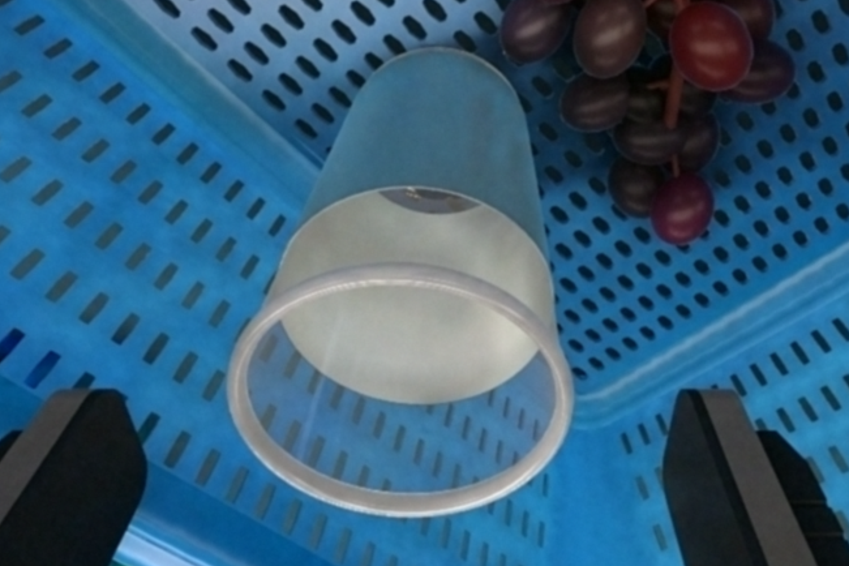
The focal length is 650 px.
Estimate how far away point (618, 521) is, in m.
0.217
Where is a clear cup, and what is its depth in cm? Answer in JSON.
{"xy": [390, 329], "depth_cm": 15.0}
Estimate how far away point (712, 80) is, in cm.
14.3
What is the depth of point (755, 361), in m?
0.216
